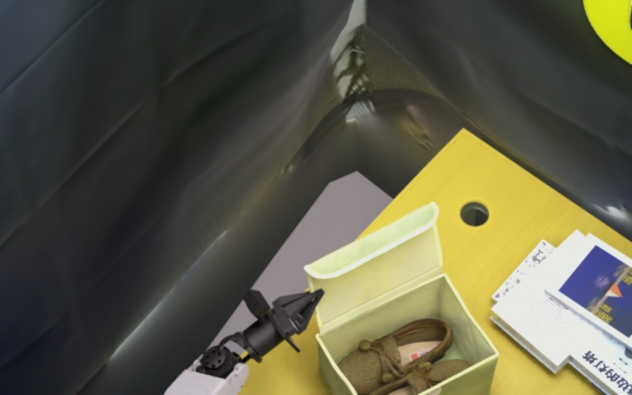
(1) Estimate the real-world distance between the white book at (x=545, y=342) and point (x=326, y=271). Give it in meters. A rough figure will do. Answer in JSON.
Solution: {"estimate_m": 0.5}
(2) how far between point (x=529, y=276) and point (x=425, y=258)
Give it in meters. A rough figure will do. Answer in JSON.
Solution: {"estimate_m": 0.3}
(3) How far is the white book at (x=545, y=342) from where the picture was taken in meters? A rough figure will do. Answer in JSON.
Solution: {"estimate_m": 3.1}
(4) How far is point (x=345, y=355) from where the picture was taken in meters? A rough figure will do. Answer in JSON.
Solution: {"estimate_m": 3.2}
